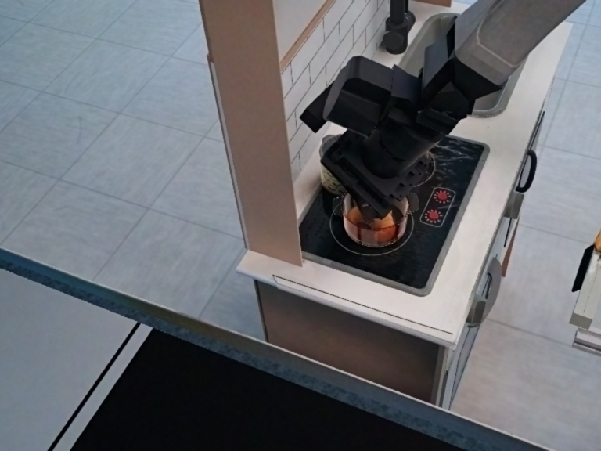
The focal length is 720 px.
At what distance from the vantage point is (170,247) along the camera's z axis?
1825 millimetres

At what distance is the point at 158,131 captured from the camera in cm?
211.6

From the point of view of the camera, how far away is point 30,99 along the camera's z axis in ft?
7.412

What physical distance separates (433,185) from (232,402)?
1.577 ft

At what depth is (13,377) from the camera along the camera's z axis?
24.81 inches

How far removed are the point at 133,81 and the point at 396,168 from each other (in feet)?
5.488

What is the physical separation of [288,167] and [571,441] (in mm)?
989

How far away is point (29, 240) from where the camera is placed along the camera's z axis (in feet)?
6.138

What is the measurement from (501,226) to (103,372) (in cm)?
65.8

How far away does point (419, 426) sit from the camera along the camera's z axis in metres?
0.616

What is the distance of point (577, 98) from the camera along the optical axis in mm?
2086

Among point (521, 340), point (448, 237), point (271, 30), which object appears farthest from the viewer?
point (521, 340)

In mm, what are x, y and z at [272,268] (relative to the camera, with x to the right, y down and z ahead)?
(-35, 54, 900)

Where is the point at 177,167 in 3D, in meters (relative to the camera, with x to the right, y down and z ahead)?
(-0.345, -0.161, 2.011)

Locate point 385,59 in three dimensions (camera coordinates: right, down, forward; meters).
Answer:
(0.137, -0.268, 1.162)

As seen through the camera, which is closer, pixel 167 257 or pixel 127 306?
pixel 127 306

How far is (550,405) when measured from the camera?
1.480 meters

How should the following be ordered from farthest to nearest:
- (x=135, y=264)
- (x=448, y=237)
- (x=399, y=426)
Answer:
(x=135, y=264), (x=448, y=237), (x=399, y=426)

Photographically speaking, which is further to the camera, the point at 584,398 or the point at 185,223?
the point at 185,223

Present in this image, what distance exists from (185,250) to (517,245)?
0.821 m

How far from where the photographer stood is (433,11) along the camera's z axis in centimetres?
123.9

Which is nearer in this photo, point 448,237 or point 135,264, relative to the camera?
point 448,237

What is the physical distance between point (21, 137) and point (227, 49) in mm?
1653
